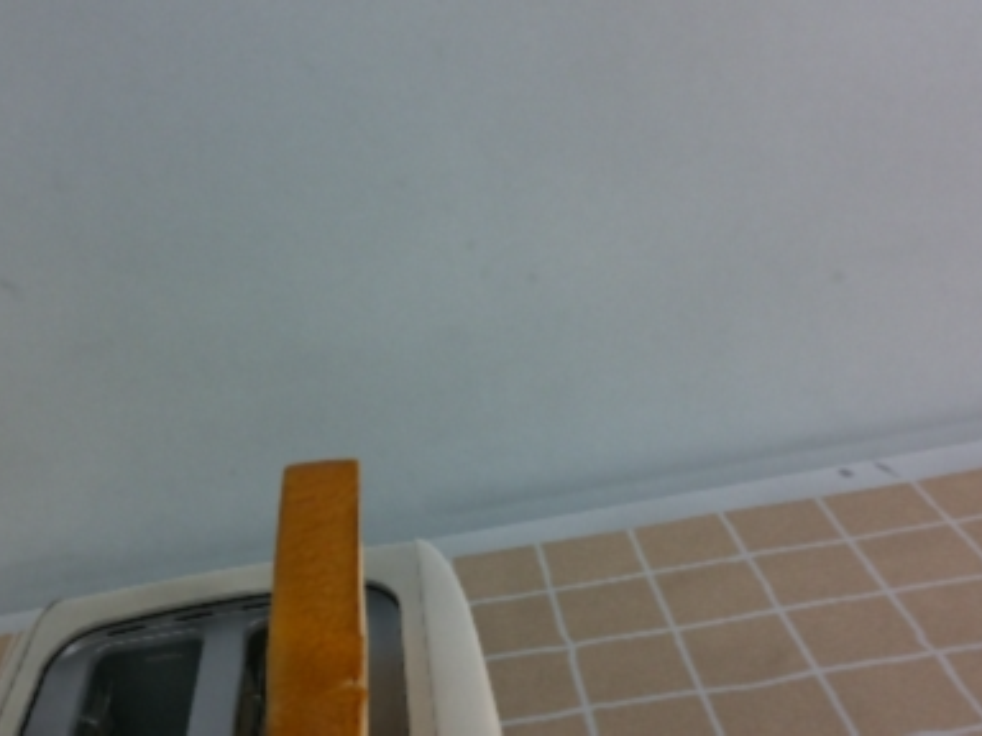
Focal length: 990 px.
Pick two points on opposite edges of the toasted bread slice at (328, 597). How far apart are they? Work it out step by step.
Physical span ≈ 1.8 cm
Edge pixels: (271, 597), (365, 597)
Apparent span = 365 − 271 = 94 px
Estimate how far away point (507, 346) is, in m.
0.498
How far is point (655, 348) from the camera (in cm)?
50.1
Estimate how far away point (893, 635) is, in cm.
41.9
